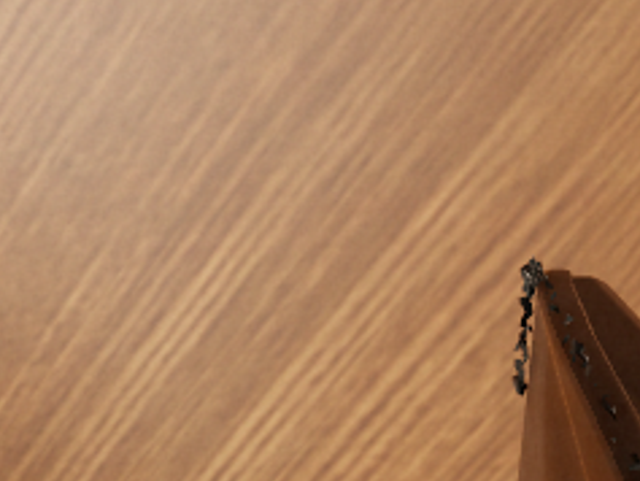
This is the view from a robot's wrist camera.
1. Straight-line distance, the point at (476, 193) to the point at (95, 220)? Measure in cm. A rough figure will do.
about 5 cm
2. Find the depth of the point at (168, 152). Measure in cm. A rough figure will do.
about 27 cm
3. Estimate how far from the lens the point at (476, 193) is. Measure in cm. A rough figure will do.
about 27 cm
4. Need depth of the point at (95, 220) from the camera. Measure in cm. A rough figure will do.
about 28 cm
